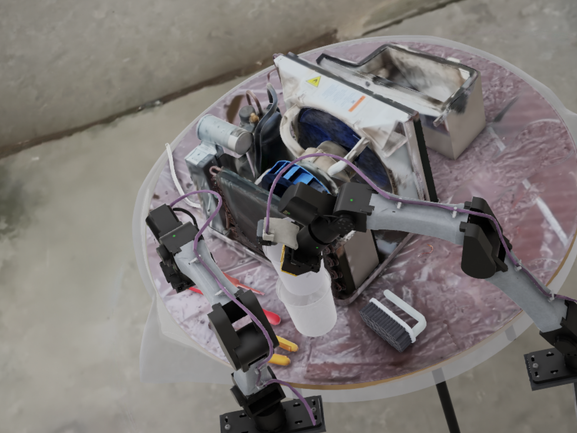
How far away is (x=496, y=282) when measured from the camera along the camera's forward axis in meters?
2.95

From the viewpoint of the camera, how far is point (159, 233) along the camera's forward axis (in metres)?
3.04

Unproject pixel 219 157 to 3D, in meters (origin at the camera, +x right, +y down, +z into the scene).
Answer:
(-0.148, -0.126, 3.406)

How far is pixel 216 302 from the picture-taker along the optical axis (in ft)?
9.32

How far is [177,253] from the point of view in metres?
2.94

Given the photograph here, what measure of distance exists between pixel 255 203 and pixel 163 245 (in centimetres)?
36.2

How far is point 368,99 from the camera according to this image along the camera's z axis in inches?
129.38

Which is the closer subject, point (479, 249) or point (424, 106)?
point (479, 249)

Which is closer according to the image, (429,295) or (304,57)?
(429,295)

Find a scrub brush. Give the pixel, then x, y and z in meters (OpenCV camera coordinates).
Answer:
(377, 318), at (0.181, 0.206, 3.237)

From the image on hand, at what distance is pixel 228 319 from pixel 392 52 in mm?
1019

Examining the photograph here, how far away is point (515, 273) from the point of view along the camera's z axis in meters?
2.94

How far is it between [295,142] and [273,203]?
16.9 centimetres

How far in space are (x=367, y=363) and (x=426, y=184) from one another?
1.371ft

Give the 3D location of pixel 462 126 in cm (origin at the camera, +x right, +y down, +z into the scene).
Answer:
(37.9, -19.6, 349.8)

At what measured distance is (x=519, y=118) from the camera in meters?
3.58

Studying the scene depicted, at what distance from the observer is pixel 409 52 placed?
357.0 centimetres
